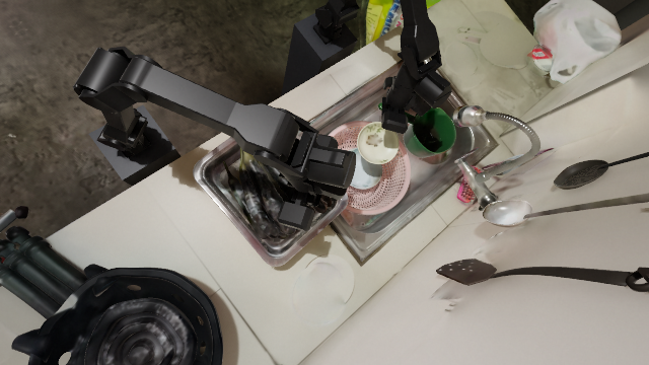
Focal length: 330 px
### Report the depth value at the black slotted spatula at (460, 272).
582mm

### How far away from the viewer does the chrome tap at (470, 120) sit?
712mm

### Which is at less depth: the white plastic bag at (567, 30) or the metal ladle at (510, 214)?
The metal ladle

